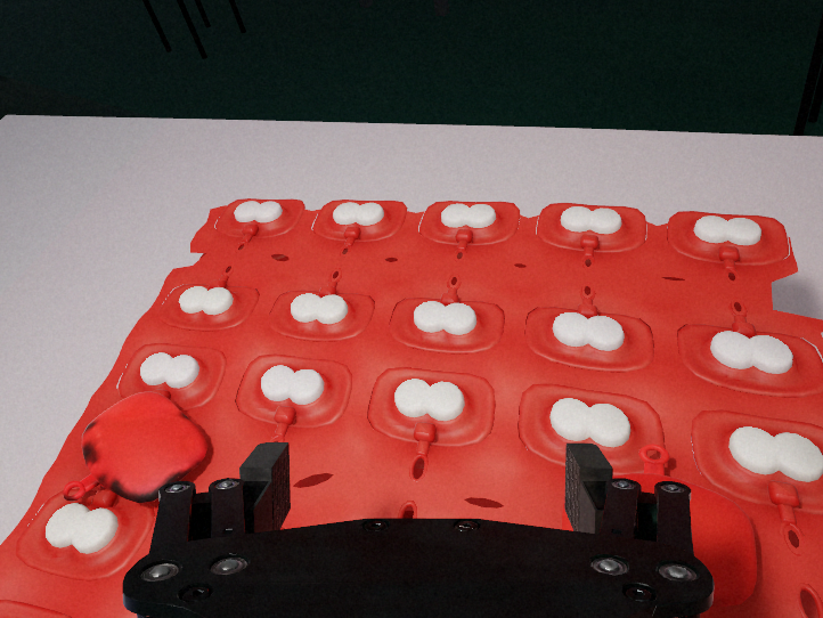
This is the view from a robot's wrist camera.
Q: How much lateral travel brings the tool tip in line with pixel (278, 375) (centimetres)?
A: 6.1 cm to the left
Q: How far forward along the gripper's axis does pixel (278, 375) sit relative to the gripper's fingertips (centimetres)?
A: about 9.8 cm
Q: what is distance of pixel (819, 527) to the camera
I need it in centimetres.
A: about 19.8 cm
